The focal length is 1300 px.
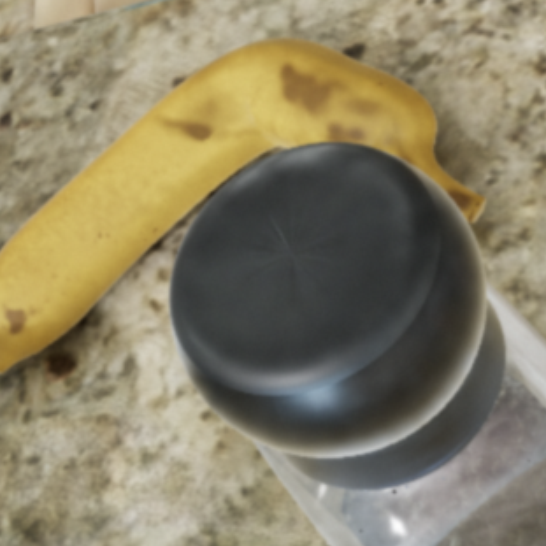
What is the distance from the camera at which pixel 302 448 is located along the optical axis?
0.209 meters

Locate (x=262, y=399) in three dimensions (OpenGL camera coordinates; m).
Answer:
(-0.002, -0.020, -0.201)

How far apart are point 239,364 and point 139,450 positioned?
8.74 inches

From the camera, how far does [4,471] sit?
1.422ft

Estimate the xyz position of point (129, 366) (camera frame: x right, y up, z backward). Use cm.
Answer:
(-4.8, -3.1, -43.5)

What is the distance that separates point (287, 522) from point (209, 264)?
18.6 cm

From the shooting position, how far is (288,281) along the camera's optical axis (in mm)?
205

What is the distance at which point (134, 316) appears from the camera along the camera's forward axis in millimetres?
444

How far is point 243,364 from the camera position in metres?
0.201

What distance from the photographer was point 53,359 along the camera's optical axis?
44.9 centimetres

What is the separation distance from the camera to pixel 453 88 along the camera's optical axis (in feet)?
1.441

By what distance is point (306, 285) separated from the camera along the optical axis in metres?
0.204

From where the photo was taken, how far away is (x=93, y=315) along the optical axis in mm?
452

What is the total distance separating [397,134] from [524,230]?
0.049m

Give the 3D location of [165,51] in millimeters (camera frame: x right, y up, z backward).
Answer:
(-41, 84, -503)

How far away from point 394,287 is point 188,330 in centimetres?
3.5

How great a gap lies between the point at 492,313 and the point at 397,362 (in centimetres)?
4.0
